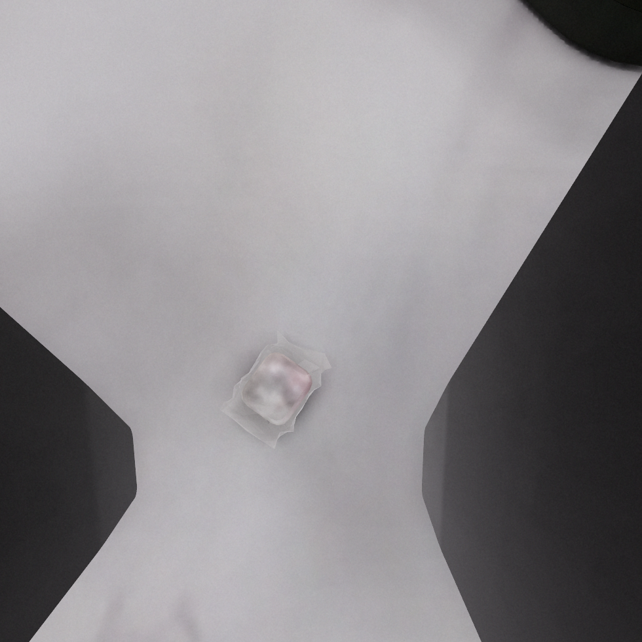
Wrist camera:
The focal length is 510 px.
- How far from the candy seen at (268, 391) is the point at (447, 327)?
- 5.0 cm.
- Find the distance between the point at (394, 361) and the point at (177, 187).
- 7.9 cm.
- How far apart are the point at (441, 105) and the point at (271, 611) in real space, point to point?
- 14.6 cm.
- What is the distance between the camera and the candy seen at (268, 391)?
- 12.4 cm.
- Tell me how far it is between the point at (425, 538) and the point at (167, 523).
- 6.2 cm.
